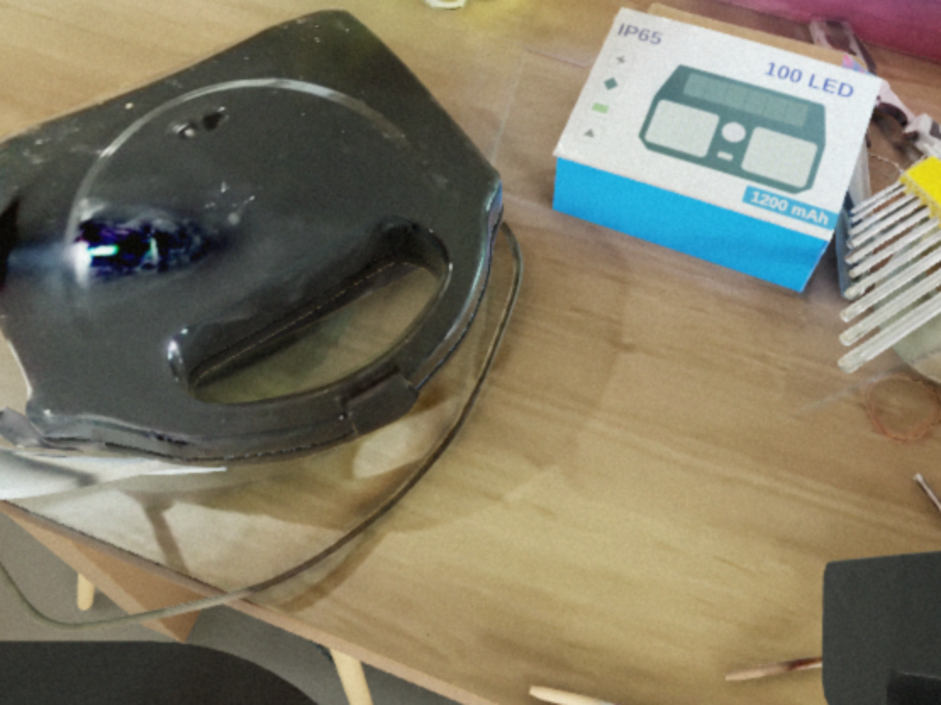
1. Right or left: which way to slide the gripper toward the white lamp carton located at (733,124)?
Right
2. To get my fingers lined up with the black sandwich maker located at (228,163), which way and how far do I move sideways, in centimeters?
Left 10.1 centimeters
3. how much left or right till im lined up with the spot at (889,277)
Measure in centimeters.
Right 22.6 centimeters
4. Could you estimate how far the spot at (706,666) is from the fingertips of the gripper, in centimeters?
33.5 centimeters
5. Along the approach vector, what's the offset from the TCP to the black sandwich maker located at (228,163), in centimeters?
33.7 centimeters
